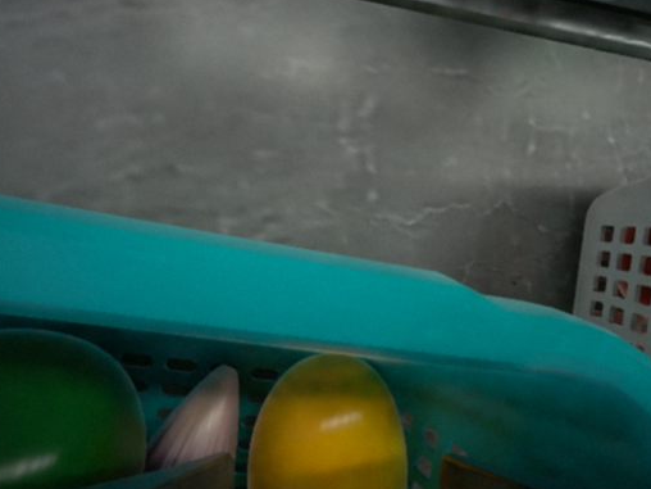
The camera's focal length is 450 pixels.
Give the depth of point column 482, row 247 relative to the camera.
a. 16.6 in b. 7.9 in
b. 7.9 in

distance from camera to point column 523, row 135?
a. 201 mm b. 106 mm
a. 201 mm

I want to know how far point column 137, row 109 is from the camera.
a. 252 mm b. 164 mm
b. 164 mm

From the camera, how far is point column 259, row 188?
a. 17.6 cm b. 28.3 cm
a. 17.6 cm

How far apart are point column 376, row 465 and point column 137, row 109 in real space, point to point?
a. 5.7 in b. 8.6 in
a. 5.7 in

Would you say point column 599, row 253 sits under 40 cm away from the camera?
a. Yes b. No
a. Yes

